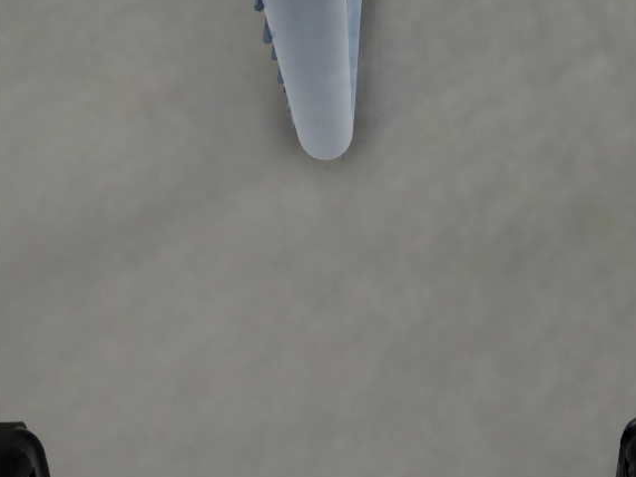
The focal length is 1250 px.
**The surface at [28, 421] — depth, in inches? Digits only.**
7.7

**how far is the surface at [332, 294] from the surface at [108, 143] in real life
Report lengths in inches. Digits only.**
1.7

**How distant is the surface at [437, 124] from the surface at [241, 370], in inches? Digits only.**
1.9

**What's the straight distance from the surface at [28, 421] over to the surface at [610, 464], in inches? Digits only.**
3.6

